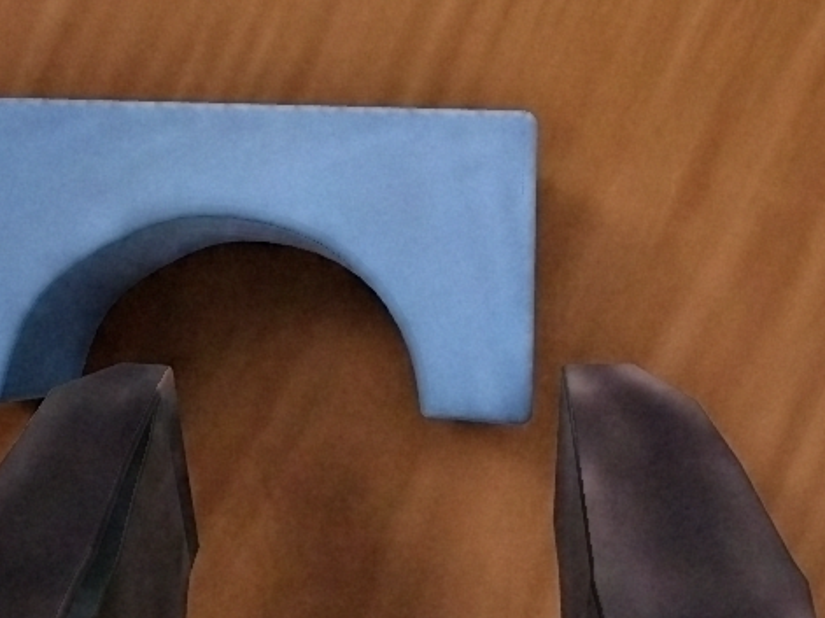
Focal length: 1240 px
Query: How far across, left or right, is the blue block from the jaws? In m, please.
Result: Left: 0.036 m.
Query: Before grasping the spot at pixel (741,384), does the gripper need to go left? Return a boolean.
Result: False
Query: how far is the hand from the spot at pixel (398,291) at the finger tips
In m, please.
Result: 0.017 m.
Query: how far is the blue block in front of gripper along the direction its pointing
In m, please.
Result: 0.009 m.
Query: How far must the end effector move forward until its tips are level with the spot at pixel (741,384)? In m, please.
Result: 0.023 m.
